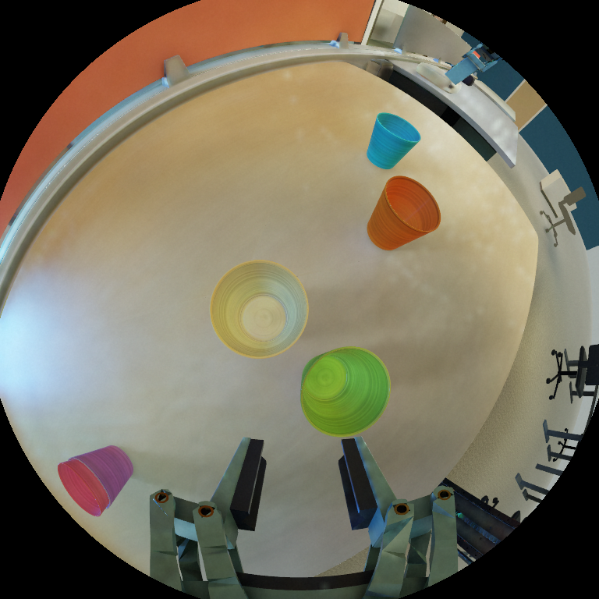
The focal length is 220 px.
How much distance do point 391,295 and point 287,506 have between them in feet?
1.061

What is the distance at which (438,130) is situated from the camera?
1.259ft

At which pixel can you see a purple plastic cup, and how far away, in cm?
(116, 460), 15.5 cm

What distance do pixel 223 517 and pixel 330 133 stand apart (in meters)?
0.477

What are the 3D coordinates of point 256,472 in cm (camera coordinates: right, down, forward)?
(-2.0, 8.1, 7.8)

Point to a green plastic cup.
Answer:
[355, 404]

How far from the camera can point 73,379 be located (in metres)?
0.189

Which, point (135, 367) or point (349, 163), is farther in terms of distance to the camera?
point (349, 163)

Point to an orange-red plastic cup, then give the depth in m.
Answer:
(399,214), 0.266 m

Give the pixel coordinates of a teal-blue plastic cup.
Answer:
(390, 147)

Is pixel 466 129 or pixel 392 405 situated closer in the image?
pixel 392 405

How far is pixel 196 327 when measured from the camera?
233 millimetres

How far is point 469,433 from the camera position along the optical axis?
0.243 m

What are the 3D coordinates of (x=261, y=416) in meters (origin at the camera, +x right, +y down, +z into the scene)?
(-0.043, 0.135, 0.222)

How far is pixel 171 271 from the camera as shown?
24.1cm

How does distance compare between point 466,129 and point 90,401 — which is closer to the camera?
point 90,401

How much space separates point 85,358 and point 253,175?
0.373 meters

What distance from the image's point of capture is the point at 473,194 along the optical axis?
34.3 centimetres

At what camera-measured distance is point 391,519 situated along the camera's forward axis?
43mm

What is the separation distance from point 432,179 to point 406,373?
0.362 metres

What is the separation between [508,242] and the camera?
33.5cm

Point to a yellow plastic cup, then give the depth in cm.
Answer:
(259, 319), 24.1 cm
